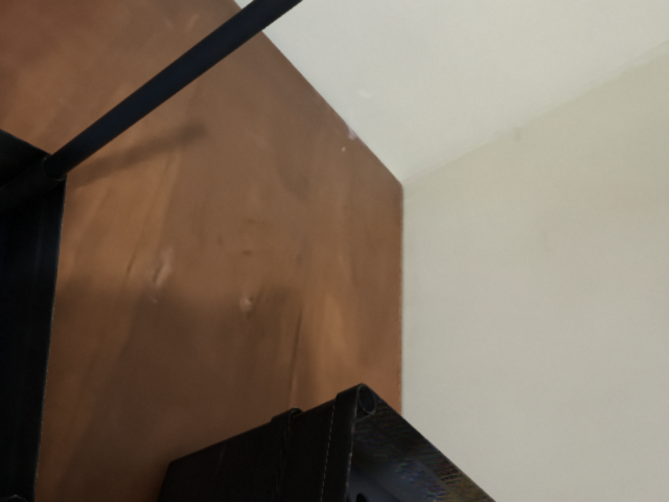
camera-to-black rod at (95, 132) distance: 36.7 centimetres
distance camera to pixel (178, 72): 33.8 centimetres
depth of pixel (407, 457): 40.2 centimetres
pixel (60, 207) z-depth: 38.7 centimetres
pixel (83, 136) depth value: 37.2 centimetres
Distance (pixel (60, 207), the black rod at (95, 132)): 4.9 centimetres
d(pixel (83, 136), pixel (56, 160)): 2.3 centimetres
